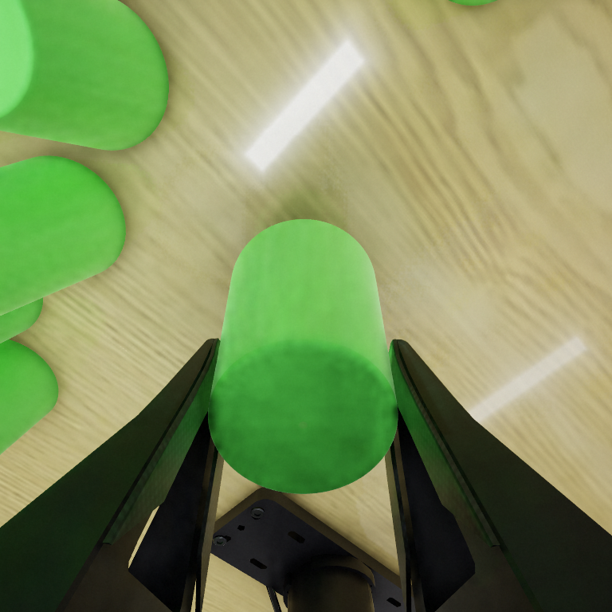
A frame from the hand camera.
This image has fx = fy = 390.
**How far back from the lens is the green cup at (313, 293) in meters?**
about 0.098 meters

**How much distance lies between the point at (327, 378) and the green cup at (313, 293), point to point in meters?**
about 0.024 meters

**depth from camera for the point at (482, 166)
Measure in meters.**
about 0.193 meters

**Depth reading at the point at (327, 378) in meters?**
about 0.083 meters

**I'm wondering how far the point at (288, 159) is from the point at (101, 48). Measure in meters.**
about 0.086 meters

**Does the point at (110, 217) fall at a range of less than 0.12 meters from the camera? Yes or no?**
no

